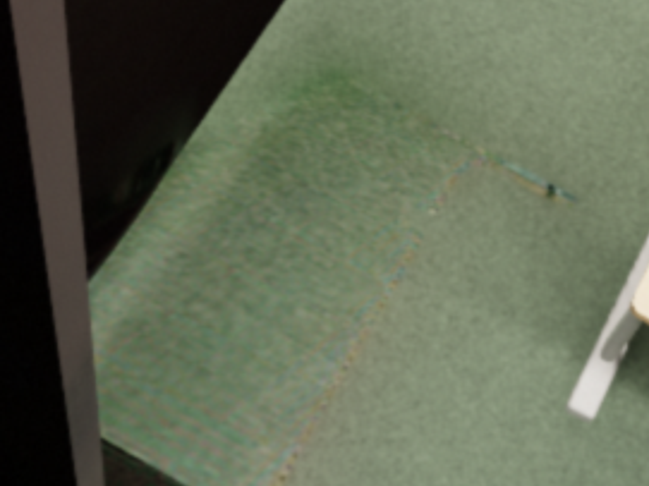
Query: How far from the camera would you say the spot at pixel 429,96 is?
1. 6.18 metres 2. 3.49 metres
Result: 2. 3.49 metres
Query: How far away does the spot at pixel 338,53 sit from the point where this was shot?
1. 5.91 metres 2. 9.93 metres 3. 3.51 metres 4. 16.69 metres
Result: 3. 3.51 metres
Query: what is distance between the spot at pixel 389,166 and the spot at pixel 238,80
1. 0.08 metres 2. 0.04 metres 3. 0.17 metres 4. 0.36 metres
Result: 4. 0.36 metres
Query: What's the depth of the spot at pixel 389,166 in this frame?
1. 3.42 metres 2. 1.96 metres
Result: 1. 3.42 metres
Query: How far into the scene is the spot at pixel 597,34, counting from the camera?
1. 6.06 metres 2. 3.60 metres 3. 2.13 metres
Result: 2. 3.60 metres
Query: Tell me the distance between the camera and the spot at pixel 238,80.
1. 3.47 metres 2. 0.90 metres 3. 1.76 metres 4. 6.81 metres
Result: 1. 3.47 metres
